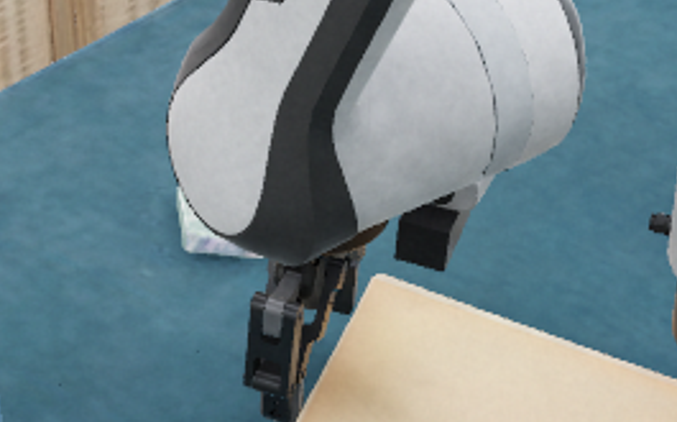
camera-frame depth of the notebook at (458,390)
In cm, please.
93.5

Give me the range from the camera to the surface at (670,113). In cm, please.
121.9

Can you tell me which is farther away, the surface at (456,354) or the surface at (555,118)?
surface at (456,354)

